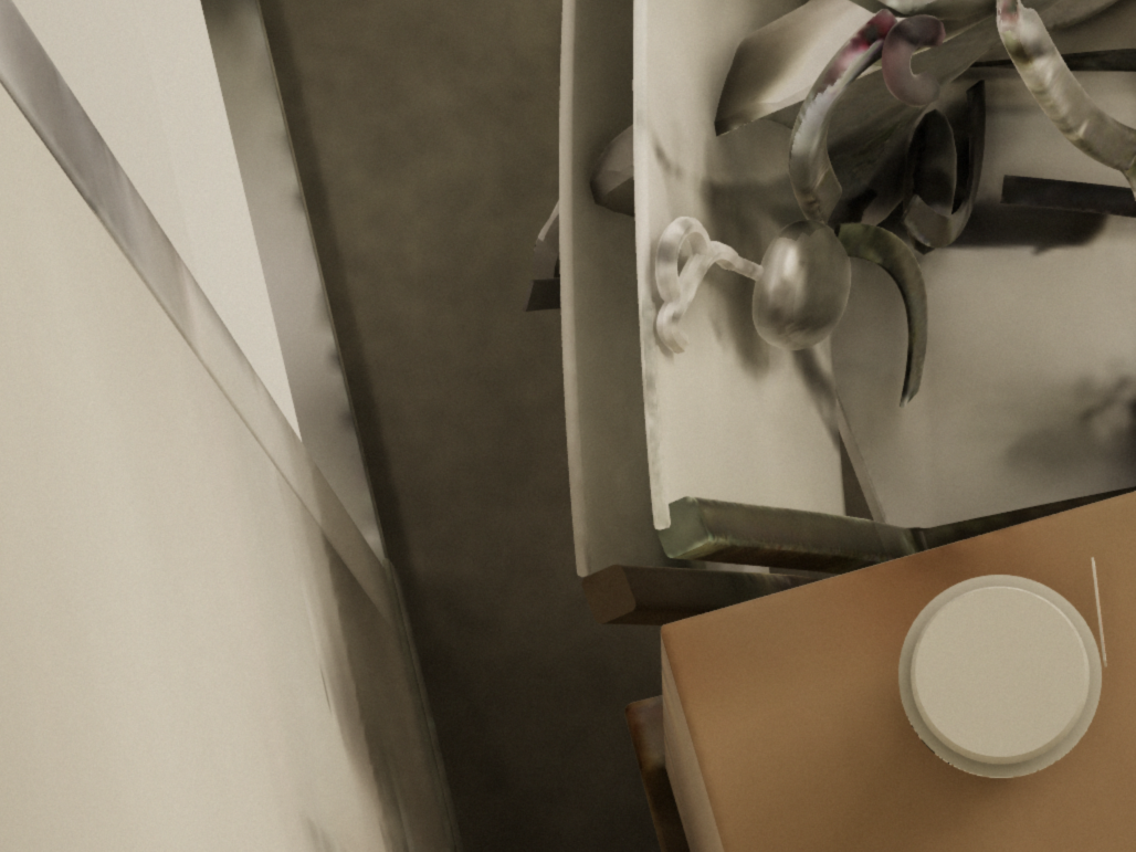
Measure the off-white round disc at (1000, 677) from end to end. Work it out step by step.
Physical span ≈ 8.2 cm
Edge pixels: (1000, 574), (1000, 777)
Span in the image = 777 − 574 = 203 px
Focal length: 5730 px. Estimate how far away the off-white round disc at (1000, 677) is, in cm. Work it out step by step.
Depth = focal length × physical span / span in the image = 5730 × 8.2 / 203 = 231.5 cm
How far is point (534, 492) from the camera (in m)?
3.760
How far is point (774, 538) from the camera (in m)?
2.901
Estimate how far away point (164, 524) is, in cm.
214.0
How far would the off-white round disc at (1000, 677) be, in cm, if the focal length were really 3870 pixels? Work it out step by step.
Depth = focal length × physical span / span in the image = 3870 × 8.2 / 203 = 156.3 cm
